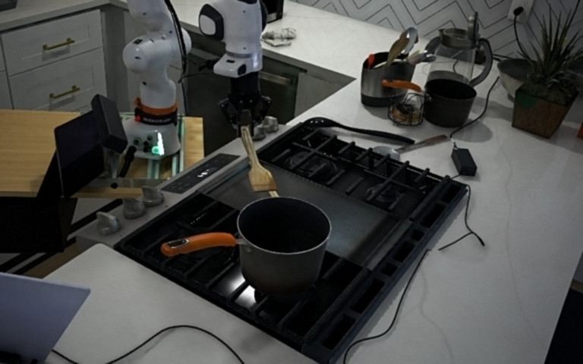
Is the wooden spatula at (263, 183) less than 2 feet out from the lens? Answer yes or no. No
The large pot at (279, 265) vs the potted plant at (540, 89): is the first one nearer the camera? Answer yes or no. Yes
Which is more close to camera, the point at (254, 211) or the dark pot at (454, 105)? The point at (254, 211)
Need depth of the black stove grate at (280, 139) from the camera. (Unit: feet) 5.9 feet
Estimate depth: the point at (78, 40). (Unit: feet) 9.3 feet
